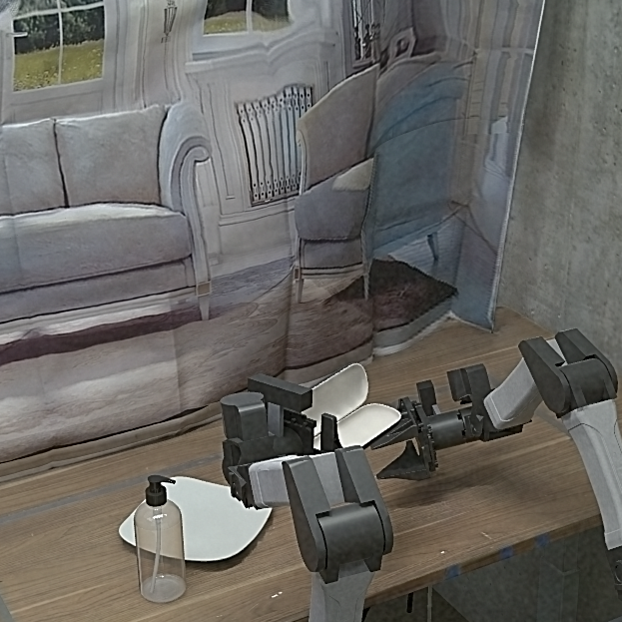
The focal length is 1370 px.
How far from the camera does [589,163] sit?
261.3 cm

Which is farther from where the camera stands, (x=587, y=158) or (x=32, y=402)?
(x=587, y=158)

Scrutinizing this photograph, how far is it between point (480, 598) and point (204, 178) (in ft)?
4.745

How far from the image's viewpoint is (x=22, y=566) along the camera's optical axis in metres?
2.096

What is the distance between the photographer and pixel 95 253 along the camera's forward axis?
7.520 feet

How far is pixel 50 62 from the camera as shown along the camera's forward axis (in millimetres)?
2171

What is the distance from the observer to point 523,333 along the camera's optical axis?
2809 mm

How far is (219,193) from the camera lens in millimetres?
2321

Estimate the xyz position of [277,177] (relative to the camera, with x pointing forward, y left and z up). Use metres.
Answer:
(2.365, 0.059, 0.232)

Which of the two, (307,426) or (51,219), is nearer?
(307,426)

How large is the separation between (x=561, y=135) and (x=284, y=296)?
664mm

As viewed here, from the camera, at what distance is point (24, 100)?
2190 millimetres

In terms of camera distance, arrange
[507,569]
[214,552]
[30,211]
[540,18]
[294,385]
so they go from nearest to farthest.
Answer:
1. [294,385]
2. [214,552]
3. [30,211]
4. [540,18]
5. [507,569]

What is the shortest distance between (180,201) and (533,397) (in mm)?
698

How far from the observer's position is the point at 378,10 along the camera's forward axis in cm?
240.1

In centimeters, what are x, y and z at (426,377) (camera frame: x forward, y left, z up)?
(263.9, -22.4, -12.9)

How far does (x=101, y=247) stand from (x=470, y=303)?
855 millimetres
